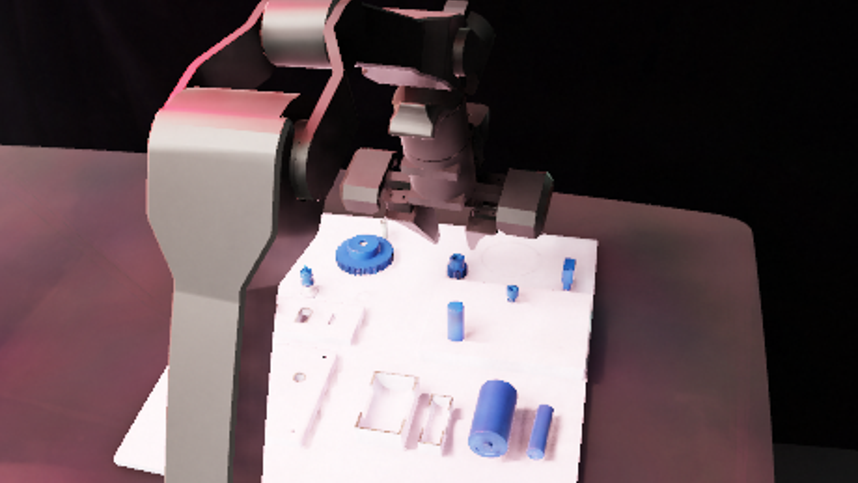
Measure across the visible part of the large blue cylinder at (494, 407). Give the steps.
Actual size ≈ 6.4 cm
Opposite edges: (485, 456), (500, 380)
Apparent size = √((500 - 485)² + (456 - 380)²) = 77 px
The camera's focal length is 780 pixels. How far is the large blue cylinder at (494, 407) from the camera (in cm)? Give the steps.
Depth = focal length × actual size / apparent size = 780 × 6.4 / 77 = 64.8 cm
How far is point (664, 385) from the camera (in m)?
0.692
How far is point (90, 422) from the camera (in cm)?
63.7
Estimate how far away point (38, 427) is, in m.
0.628
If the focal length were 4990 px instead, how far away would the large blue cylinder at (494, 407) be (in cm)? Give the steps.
Depth = focal length × actual size / apparent size = 4990 × 6.4 / 77 = 414.8 cm
